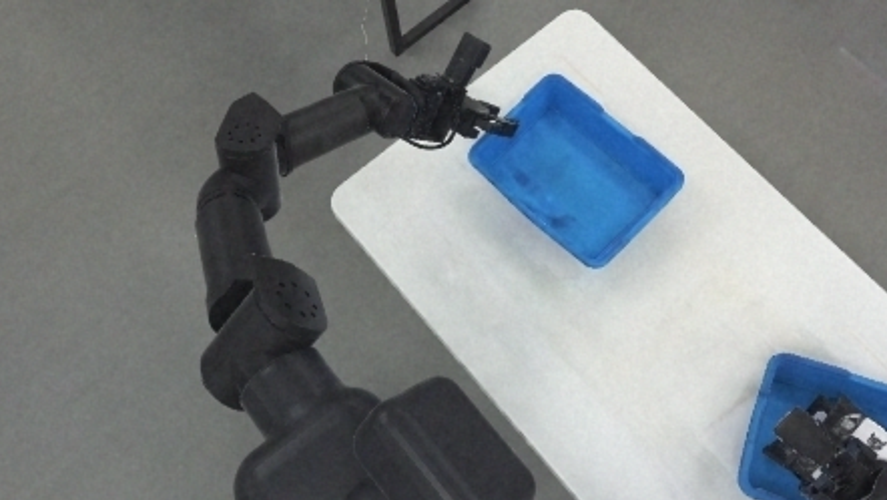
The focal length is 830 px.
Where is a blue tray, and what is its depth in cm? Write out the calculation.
Position in the image: (576, 157)
Edges: (509, 111), (643, 228)
Apparent size = sqrt((643 - 509)^2 + (228 - 111)^2) = 178 px
Real size: about 32.2 cm
Depth = focal length * real size / apparent size = 830 * 32.2 / 178 = 150.1 cm
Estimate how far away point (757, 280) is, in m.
1.443
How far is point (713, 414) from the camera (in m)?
1.388
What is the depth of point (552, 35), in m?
1.617
